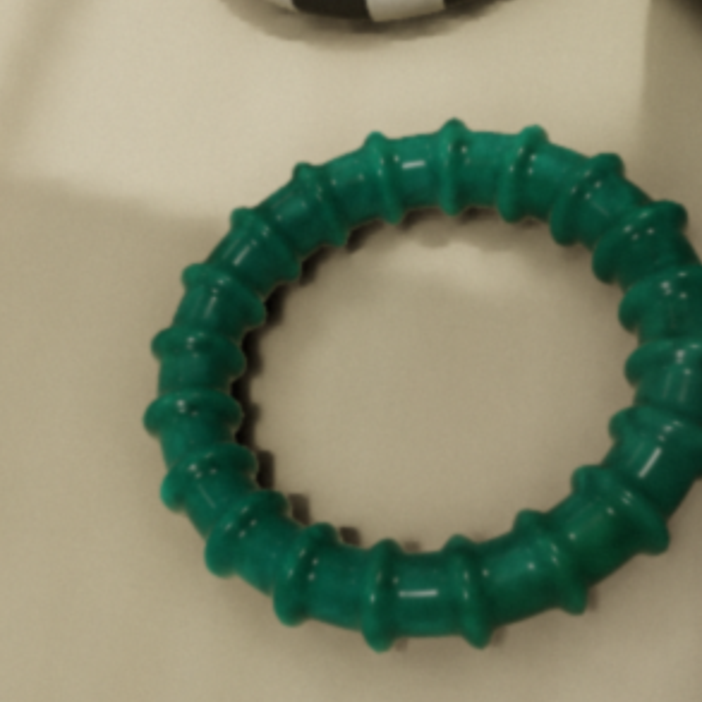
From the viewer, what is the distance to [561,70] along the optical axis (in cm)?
15.1

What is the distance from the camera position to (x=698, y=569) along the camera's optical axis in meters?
0.115

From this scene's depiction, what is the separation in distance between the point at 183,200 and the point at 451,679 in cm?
7.4

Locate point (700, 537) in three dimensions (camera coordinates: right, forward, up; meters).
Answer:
(0.034, 0.117, -0.019)

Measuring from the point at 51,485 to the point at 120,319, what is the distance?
2.4 cm

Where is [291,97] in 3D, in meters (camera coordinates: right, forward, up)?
(-0.008, 0.160, 0.035)

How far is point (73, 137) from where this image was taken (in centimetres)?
16.6

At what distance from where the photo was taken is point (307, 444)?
5.18 inches

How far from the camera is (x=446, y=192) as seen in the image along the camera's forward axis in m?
0.135

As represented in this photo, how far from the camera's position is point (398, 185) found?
0.137m

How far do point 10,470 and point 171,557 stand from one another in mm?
26

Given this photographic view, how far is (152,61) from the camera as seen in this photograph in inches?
6.69

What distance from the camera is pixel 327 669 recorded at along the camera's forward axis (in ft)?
0.385

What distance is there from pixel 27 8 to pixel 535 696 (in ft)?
0.435

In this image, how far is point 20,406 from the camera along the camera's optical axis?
14.3 centimetres

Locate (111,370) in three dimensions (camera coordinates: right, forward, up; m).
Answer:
(-0.030, 0.143, -0.002)
